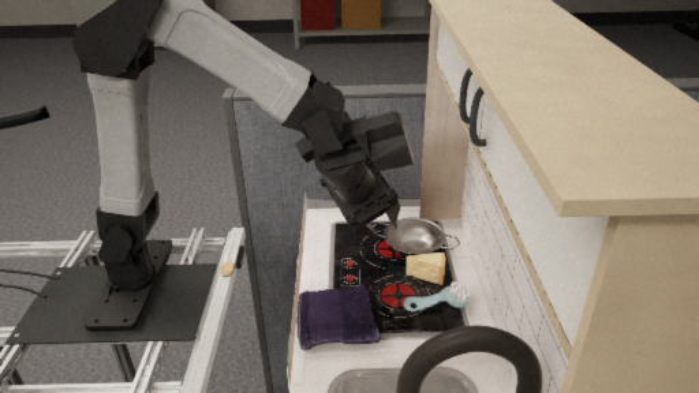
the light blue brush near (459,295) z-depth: 77 centimetres
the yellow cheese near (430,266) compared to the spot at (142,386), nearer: the spot at (142,386)
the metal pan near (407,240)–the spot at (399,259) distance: 5 centimetres
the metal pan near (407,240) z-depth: 92 centimetres
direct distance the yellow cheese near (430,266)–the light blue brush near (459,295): 7 centimetres
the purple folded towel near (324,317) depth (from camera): 74 centimetres
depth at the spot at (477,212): 85 centimetres
